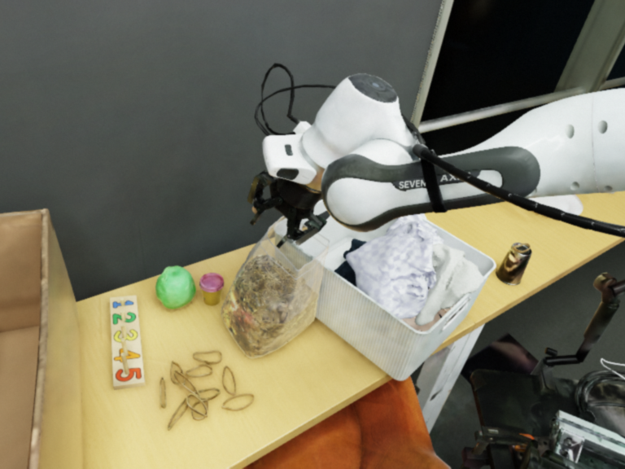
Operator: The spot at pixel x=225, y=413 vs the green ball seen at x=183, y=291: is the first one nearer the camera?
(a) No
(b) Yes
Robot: (b)
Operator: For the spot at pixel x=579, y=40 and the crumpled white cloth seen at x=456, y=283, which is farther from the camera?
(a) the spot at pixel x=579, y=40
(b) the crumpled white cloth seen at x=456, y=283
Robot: (a)
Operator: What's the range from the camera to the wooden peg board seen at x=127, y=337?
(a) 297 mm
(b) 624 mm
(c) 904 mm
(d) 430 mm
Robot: (c)
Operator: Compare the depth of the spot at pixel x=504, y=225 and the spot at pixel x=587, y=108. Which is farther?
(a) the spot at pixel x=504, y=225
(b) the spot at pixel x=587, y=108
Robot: (a)
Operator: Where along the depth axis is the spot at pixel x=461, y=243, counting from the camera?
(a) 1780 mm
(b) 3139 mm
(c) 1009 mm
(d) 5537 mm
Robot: (c)
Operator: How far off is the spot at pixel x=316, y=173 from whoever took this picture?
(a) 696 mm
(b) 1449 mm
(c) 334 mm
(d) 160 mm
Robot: (a)
